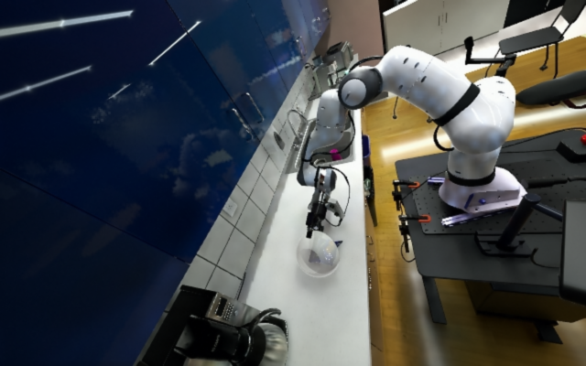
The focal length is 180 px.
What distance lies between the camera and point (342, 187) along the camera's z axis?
1104mm

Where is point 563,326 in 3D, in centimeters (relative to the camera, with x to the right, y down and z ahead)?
(142.4, 75.4, 94.9)

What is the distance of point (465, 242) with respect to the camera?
2.049 ft

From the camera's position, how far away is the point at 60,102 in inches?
9.91

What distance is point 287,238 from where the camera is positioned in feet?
3.361

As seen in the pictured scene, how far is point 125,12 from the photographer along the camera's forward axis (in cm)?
33.7

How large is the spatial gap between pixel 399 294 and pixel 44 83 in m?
1.823

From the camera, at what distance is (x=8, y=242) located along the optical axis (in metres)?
0.203

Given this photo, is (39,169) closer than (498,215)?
Yes

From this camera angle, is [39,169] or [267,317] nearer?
[39,169]

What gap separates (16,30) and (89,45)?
6.9 cm

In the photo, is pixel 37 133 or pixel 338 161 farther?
pixel 338 161

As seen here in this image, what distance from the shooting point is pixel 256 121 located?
65.3 cm

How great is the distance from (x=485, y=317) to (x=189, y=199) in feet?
5.655

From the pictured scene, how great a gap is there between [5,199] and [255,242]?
38.01 inches

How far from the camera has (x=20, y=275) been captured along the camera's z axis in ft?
0.679

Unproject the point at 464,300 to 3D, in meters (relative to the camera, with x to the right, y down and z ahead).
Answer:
(1.107, 0.759, 1.163)

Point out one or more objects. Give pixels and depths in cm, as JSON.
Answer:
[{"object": "translucent bowl", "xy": [319, 256], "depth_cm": 70.8}, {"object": "cupboard door", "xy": [253, 63], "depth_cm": 68.4}, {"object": "steel coffee carafe", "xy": [271, 354], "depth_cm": 59.3}]
